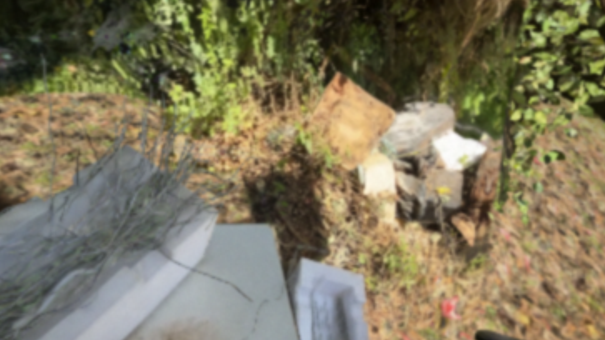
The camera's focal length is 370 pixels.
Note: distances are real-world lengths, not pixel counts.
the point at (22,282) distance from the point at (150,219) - 9.6 inches
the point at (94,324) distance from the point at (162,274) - 6.8 inches
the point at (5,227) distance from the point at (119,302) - 10.1 inches
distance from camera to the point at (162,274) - 29.4 inches
